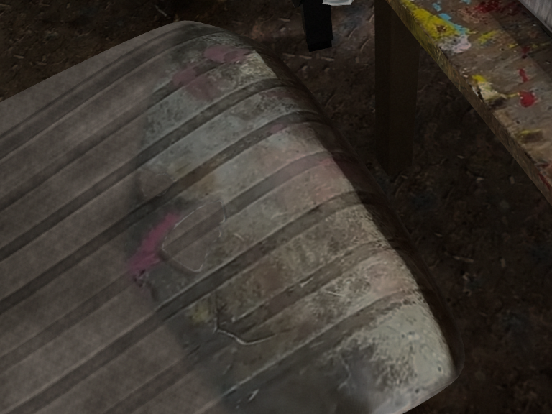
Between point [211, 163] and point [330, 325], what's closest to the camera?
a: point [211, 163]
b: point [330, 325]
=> b
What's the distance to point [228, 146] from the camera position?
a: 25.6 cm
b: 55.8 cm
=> b
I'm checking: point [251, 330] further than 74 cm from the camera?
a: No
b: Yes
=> a
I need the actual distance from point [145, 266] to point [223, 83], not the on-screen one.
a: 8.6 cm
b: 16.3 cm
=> b
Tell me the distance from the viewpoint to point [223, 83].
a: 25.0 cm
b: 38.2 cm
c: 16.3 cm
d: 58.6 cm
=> d
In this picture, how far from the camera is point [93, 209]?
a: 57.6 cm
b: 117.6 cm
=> a
